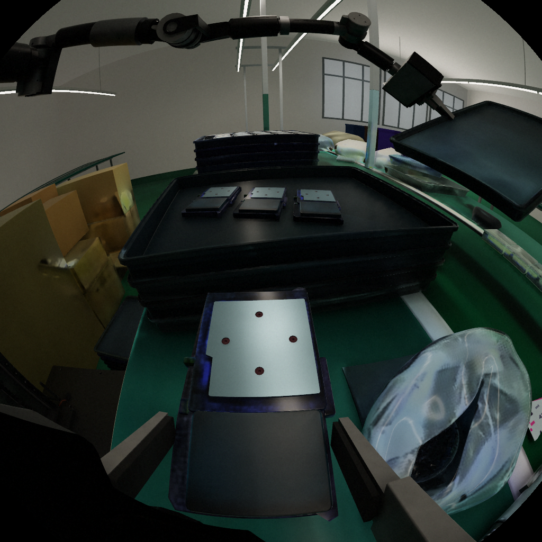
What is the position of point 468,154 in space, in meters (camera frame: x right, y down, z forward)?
(0.348, -0.206, 0.277)

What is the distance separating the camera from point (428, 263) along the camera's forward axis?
27.0 cm

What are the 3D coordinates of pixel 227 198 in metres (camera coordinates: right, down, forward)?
(-0.068, -0.113, 0.350)

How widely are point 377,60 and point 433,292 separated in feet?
1.658

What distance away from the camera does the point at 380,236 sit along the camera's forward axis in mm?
223

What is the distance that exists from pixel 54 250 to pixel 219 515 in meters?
1.229

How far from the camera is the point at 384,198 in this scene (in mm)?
389

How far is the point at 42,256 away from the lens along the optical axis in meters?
0.679

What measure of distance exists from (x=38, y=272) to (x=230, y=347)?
1.107 meters

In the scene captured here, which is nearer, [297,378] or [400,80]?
[297,378]

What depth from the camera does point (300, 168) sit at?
479 millimetres

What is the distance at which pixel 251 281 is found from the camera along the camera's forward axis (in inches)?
9.27

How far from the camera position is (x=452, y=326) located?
26.2 cm

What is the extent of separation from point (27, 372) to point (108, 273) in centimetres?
88.5

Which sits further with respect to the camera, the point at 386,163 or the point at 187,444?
the point at 386,163

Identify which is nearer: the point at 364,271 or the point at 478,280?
the point at 364,271

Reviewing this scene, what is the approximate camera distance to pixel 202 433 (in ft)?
0.245
